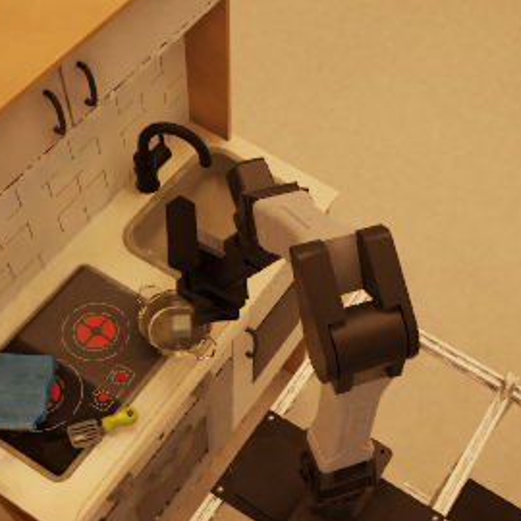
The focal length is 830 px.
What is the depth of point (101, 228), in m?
1.24
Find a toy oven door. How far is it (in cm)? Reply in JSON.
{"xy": [170, 464], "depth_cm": 123.0}
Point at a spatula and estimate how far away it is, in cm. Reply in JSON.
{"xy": [107, 427], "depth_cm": 107.2}
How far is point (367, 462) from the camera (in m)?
0.93
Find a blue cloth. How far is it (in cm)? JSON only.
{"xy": [26, 386], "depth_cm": 109.2}
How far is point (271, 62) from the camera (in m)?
2.39
